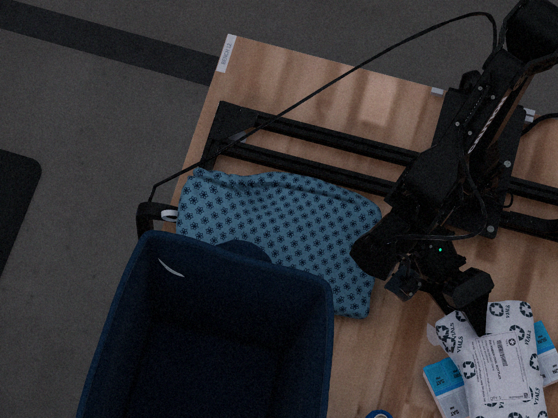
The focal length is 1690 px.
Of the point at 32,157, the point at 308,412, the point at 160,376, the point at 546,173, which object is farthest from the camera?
the point at 32,157

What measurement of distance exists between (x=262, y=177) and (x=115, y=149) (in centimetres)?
104.8

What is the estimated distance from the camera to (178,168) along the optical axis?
134.17 inches

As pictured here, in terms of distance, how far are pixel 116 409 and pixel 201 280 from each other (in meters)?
0.208

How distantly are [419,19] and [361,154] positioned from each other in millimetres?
1099

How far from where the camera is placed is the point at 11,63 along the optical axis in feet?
11.453

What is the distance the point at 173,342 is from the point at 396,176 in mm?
419

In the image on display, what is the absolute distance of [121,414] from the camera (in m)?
2.296

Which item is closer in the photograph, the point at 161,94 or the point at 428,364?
the point at 428,364

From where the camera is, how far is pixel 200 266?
2204mm

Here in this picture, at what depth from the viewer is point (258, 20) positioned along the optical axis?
3539 millimetres

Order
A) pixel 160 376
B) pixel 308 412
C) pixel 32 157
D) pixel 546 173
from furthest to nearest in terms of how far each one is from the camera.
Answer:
pixel 32 157 > pixel 546 173 > pixel 160 376 > pixel 308 412

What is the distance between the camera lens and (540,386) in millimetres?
2312

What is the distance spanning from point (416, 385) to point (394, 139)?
381 millimetres

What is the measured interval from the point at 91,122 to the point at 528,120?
1191 millimetres

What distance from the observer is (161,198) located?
3382mm

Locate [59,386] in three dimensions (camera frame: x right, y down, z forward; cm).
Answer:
(-41.9, 34.0, 323.1)

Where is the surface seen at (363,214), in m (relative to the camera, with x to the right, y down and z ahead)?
(0.120, 0.008, 2.404)

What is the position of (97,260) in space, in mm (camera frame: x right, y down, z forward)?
(-357, 101, 3330)

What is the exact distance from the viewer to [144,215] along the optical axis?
2.445 m

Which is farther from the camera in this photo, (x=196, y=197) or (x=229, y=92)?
(x=229, y=92)

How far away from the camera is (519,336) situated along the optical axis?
7.628ft
